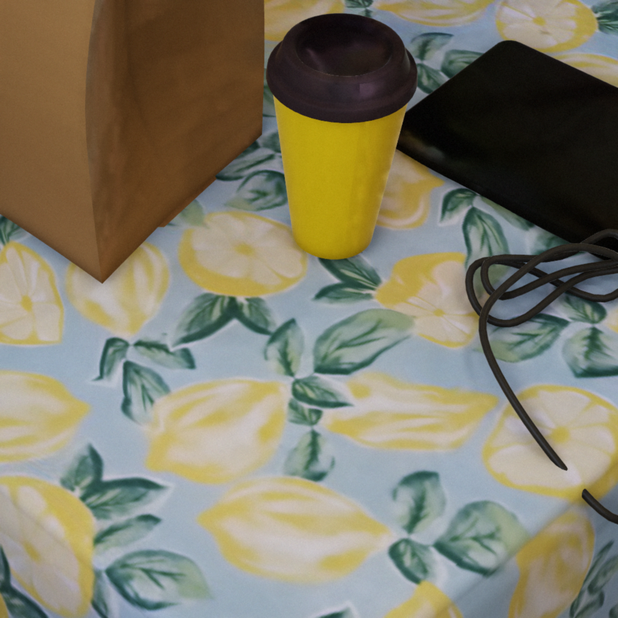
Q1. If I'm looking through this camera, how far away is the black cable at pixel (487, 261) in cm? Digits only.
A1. 87.5

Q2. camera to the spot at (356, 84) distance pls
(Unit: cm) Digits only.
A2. 80.5

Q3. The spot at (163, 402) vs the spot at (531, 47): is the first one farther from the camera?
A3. No

